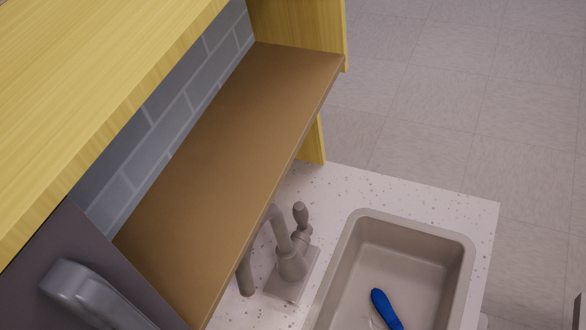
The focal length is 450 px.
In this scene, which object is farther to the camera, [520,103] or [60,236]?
[520,103]

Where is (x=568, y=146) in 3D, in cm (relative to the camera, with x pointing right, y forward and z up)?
(88.6, 143.6, 5.8)

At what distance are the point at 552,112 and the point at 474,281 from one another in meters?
1.185

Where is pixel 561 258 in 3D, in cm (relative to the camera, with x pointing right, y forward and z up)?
(73.1, 121.4, -25.5)

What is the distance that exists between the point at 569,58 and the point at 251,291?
66.70 inches

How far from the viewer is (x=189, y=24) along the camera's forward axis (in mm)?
264

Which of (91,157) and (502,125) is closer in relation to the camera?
(91,157)

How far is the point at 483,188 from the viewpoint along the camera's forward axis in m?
1.384

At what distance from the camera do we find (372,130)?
159.8 centimetres

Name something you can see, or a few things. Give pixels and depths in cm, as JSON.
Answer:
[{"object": "tap lever", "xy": [300, 219], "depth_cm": 60.0}, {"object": "spoon", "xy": [381, 308], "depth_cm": 64.9}]

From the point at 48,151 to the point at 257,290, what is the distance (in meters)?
0.466

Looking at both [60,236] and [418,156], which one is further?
[418,156]

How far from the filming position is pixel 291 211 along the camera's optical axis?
709 millimetres

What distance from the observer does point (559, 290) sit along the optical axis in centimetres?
116.3

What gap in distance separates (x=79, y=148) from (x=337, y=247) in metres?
0.493

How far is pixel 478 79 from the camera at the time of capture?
1.680 metres

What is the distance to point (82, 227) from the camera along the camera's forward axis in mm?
225

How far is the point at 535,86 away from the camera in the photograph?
5.308 ft
